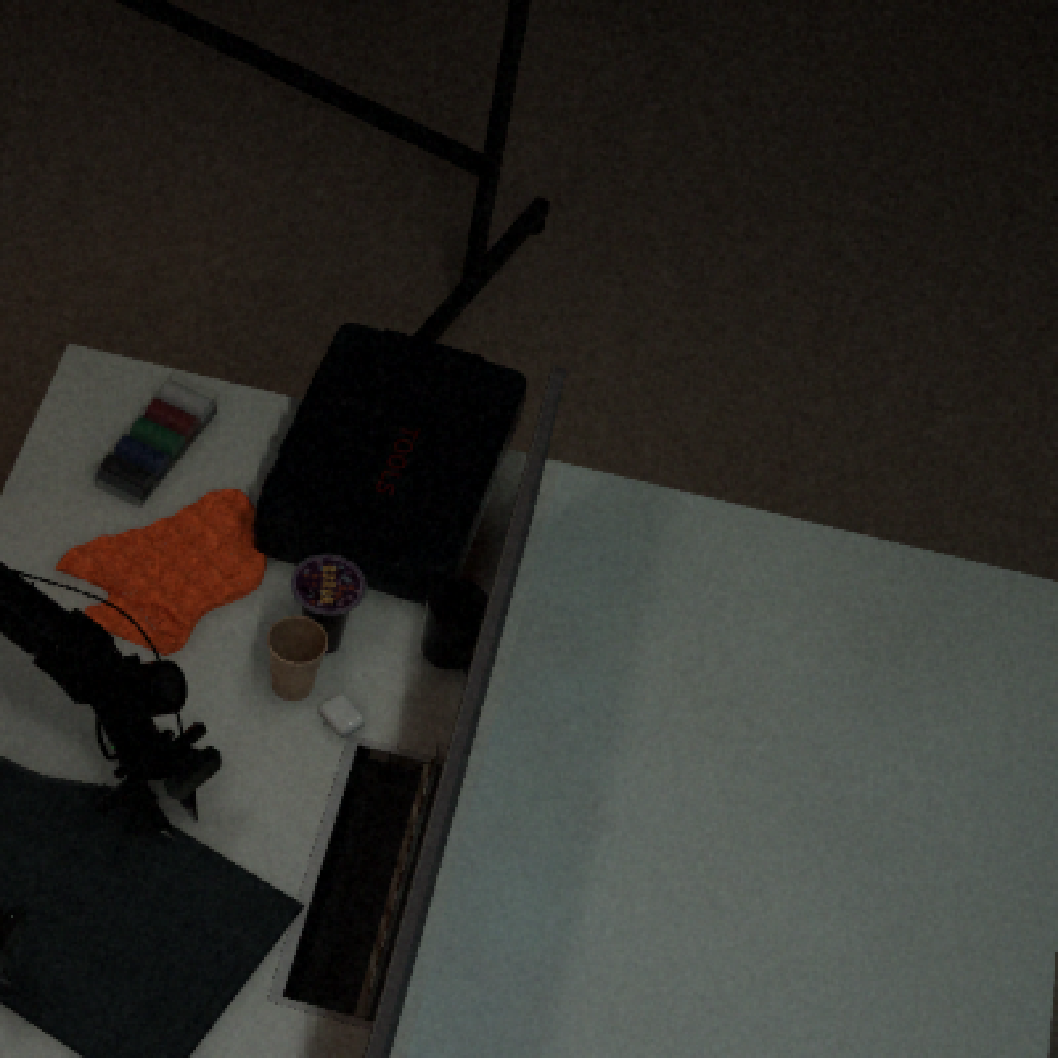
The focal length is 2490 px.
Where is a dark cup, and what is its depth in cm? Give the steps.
Location: (316, 583)
Endpoints: (309, 558), (347, 621)
Apparent span = √((347 - 309)² + (621 - 558)²) = 74 px
Physical span ≈ 9.1 cm
Depth = focal length × physical span / apparent span = 2490 × 9.1 / 74 = 306.2 cm
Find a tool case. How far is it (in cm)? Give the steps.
Location: (368, 477)
Endpoints: (291, 423), (489, 500)
Apparent span = √((489 - 291)² + (500 - 423)²) = 212 px
Physical span ≈ 27.8 cm
Depth = focal length × physical span / apparent span = 2490 × 27.8 / 212 = 326.5 cm
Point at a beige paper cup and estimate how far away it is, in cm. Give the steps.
Location: (286, 651)
Endpoints: (297, 616), (297, 700)
Apparent span = 700 - 616 = 84 px
Physical span ≈ 10.5 cm
Depth = focal length × physical span / apparent span = 2490 × 10.5 / 84 = 311.2 cm
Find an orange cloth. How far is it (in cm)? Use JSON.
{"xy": [160, 567], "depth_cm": 321.0}
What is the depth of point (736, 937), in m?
2.917
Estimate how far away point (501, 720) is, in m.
3.097
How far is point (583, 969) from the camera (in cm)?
288.2
